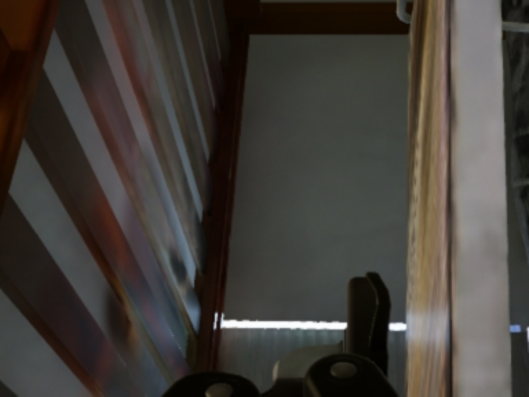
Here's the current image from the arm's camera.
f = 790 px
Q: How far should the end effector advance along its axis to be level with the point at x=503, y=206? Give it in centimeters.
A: Still 2.3 centimeters.
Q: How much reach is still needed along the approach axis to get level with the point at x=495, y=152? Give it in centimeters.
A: 3.1 centimeters.
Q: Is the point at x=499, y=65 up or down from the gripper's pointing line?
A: Go up.
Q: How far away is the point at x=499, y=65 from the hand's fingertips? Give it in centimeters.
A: Something like 6.4 centimeters.
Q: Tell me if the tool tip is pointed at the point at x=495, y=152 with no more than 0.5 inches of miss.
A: No
